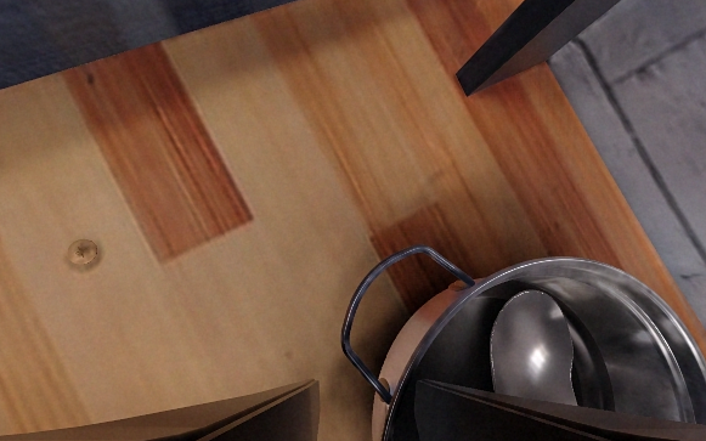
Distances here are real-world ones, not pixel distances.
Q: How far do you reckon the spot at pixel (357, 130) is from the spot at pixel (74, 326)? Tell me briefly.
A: Estimated: 4.0 in.
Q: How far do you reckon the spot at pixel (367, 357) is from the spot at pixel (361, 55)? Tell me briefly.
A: Estimated: 4.2 in.
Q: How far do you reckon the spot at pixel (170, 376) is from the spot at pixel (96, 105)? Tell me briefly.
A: Estimated: 3.3 in.
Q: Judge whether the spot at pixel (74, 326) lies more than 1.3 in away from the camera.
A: Yes.
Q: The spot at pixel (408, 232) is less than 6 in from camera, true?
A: Yes.
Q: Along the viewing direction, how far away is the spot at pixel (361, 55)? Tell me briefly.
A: Roughly 4.3 in.
